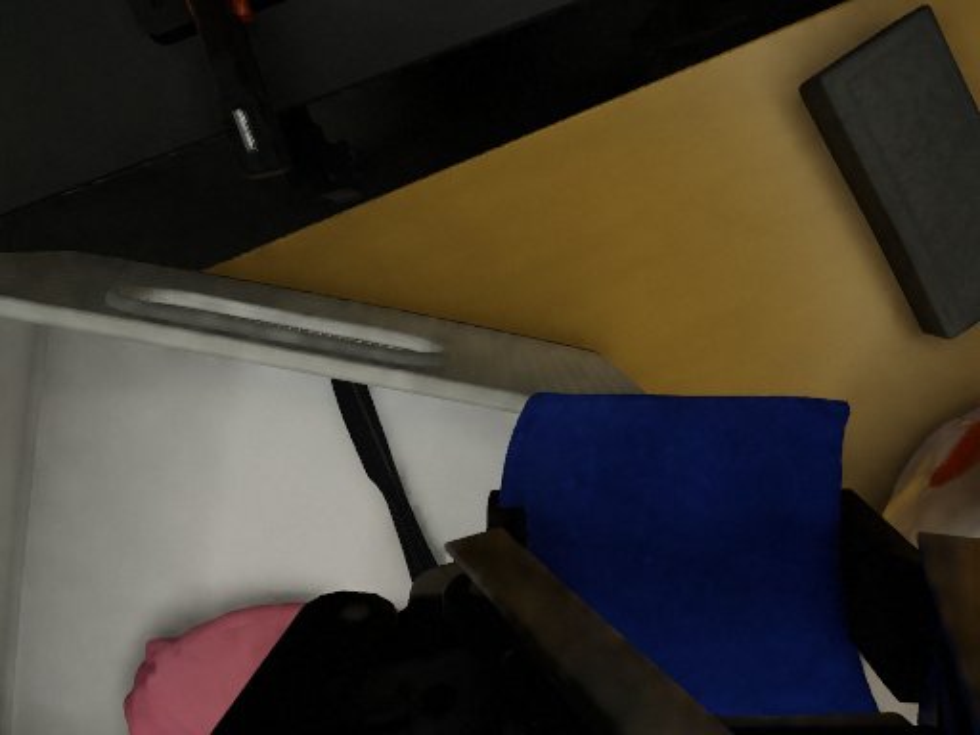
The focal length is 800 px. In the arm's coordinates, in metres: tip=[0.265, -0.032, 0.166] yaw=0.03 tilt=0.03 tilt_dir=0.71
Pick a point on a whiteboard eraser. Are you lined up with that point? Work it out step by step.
Whiteboard eraser: pixel (912, 152)
Where the gripper would land: (585, 378)
Gap right in the picture ~ 0.140 m
Gap up in the picture ~ 0.081 m
Picture right, in the arm's axes = (cos(yaw), sin(yaw)) = (cos(0.03), sin(0.03)) = (1.000, 0.030)
Picture up, in the arm's axes = (-sin(yaw), cos(yaw)) = (-0.030, 1.000)
Move = gap right * picture right + gap up * picture up = 0.140 * (1.000, 0.030) + 0.081 * (-0.030, 1.000) = (0.138, 0.085) m
Target = tip + move = (0.265, -0.032) + (0.138, 0.085) = (0.403, 0.053) m
Length of the move = sqrt(0.138**2 + 0.085**2) = 0.162 m
Lined up (within 0.02 m)? 0.162 >= 0.02, so no
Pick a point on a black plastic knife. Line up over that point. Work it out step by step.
Black plastic knife: pixel (420, 550)
Where the gripper would land: (585, 378)
Gap right in the picture ~ -0.070 m
Gap up in the picture ~ -0.101 m
Picture right, in the arm's axes = (cos(yaw), sin(yaw)) = (cos(0.03), sin(0.03)) = (1.000, 0.030)
Picture up, in the arm's axes = (-sin(yaw), cos(yaw)) = (-0.030, 1.000)
Move = gap right * picture right + gap up * picture up = -0.070 * (1.000, 0.030) + (-0.101) * (-0.030, 1.000) = (-0.067, -0.103) m
Target = tip + move = (0.265, -0.032) + (-0.067, -0.103) = (0.198, -0.135) m
Length of the move = sqrt((-0.067)**2 + (-0.103)**2) = 0.123 m
Lined up before the move (within 0.02 m)? 0.123 >= 0.02, so no
